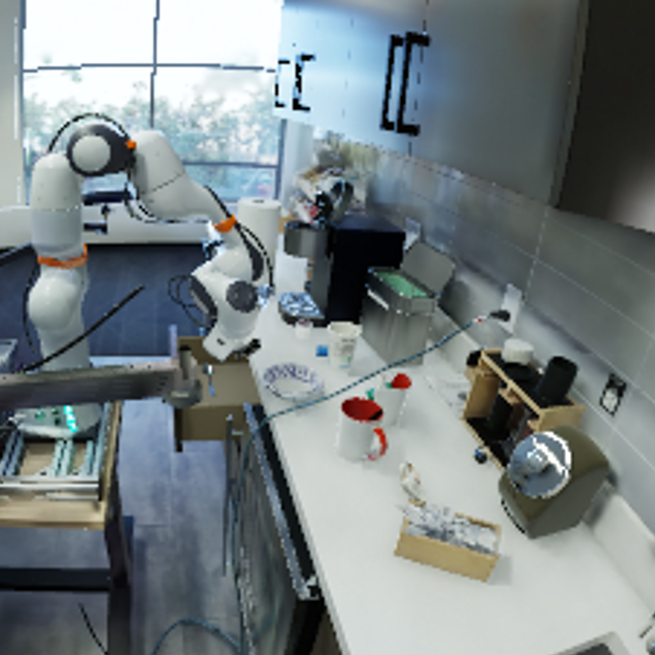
(1) how far the appliance door at [285, 653] from the black coffee machine at [349, 256]
Roughly is fine. Use a full sentence.
Solution: Going straight from the appliance door at [285, 653] to the black coffee machine at [349, 256] covers 1.1 m.
(2) Tell me the distance between the camera and the appliance door at [285, 653]. Roughly is fine. Use a full sentence.
Solution: From where the picture was taken, the appliance door at [285, 653] is about 0.9 m away.
(3) I'd like the distance from the camera to the black coffee machine at [349, 256]. Roughly is fine. Use a full sentence.
Solution: The black coffee machine at [349, 256] has a depth from the camera of 1.6 m.
(4) How far from the camera would you say the white mug at [355, 450] is? Roughly is fine. Use a full sentence.
Solution: From where the picture was taken, the white mug at [355, 450] is about 1.0 m away.
(5) Tell me how much more distant the surface at [418, 302] is than the surface at [68, 386]. Roughly is fine. Use a full sentence.
Solution: The additional distance from the camera to the surface at [418, 302], beyond the surface at [68, 386], is 1.0 m.
(6) For the surface at [198, 528] and the surface at [612, 82], which is farther from the camera? Use a full sentence.
Solution: Of the pair the surface at [198, 528] and the surface at [612, 82], the one farther out is the surface at [198, 528].
(7) What's the distance from my viewpoint to the surface at [441, 270]? Roughly is fine. Use a full sentence.
Solution: In camera coordinates, the surface at [441, 270] has a depth of 1.5 m.
(8) How far is the surface at [21, 537] from me, looking through this camera? Roughly is fine. Use a full sentence.
Solution: The distance between the lens and the surface at [21, 537] is 1.6 m.
